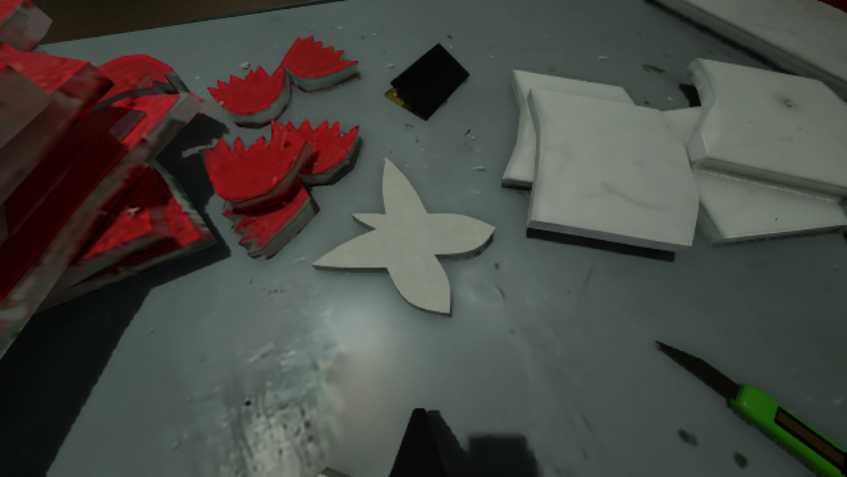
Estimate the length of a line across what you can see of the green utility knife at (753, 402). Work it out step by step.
Real size ≈ 1.6 cm
Edge pixels: (743, 418), (763, 390)
Size in the image = √((763 − 743)² + (418 − 390)²) = 34 px
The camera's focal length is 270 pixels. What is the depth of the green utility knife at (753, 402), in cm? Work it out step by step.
Depth = focal length × real size / size in the image = 270 × 1.6 / 34 = 12.7 cm
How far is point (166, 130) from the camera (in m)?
0.155
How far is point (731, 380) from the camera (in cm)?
13.5
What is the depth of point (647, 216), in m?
0.157
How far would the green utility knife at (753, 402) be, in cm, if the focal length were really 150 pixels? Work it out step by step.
Depth = focal length × real size / size in the image = 150 × 1.6 / 34 = 7.1 cm
